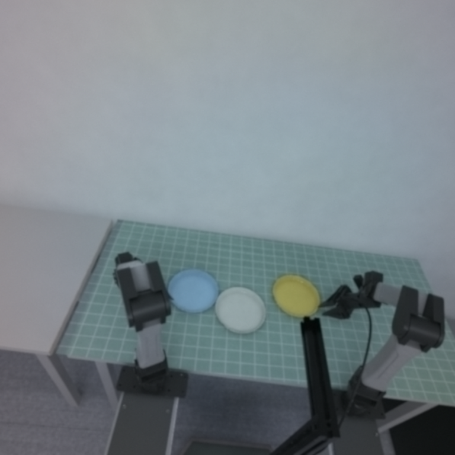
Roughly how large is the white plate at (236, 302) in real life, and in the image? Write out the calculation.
True size: about 18.1 cm
Edges: (215, 310), (265, 310)
Size in pixels = 265 - 215 = 50 px
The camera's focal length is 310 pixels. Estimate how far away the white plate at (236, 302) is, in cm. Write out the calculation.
Distance = focal length * true size / size in pixels = 310 * 18.1 / 50 = 112.2 cm
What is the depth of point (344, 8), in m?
0.801
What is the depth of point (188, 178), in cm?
119.7
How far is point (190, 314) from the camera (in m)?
1.104
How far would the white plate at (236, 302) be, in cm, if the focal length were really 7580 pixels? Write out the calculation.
Distance = focal length * true size / size in pixels = 7580 * 18.1 / 50 = 2744.0 cm
